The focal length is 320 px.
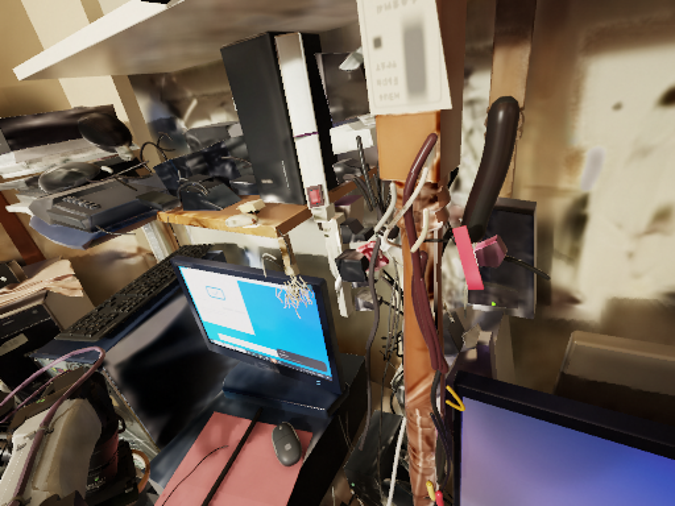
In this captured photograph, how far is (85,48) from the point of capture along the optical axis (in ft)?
1.561

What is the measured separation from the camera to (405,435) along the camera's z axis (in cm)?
71.5

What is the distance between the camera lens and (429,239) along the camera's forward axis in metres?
0.266

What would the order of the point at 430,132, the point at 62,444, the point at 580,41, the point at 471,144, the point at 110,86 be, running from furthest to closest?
the point at 110,86
the point at 471,144
the point at 580,41
the point at 62,444
the point at 430,132

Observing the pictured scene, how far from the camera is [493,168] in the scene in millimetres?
232

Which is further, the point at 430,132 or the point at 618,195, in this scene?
the point at 618,195

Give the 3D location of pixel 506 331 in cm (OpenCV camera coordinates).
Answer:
(31.9, 14.8, 60.3)

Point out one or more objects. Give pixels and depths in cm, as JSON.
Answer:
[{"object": "pink mouse mat", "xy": [255, 486], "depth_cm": 62.6}, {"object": "black keyboard", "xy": [92, 331], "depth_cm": 69.4}]

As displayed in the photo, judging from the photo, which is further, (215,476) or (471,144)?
(215,476)

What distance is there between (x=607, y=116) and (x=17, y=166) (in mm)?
1189

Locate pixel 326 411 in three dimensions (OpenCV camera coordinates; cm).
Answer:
(-2.5, 35.8, 72.3)

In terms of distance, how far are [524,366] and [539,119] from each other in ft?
1.827

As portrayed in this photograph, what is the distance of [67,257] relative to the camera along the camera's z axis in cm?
116.0

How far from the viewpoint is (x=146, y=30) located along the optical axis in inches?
16.97

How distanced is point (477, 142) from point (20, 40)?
1285 mm

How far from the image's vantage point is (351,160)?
0.507 metres

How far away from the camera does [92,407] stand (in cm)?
37.1

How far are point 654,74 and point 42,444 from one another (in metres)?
0.833
